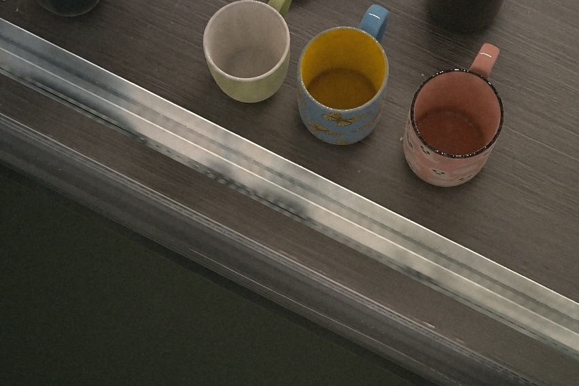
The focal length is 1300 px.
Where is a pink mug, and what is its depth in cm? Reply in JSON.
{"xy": [462, 116], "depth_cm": 131.7}
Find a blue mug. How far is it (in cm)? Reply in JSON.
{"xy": [334, 79], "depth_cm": 132.8}
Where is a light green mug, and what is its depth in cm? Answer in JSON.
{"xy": [264, 49], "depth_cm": 133.0}
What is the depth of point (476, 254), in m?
0.874
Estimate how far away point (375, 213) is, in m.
0.879
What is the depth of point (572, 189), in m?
1.310
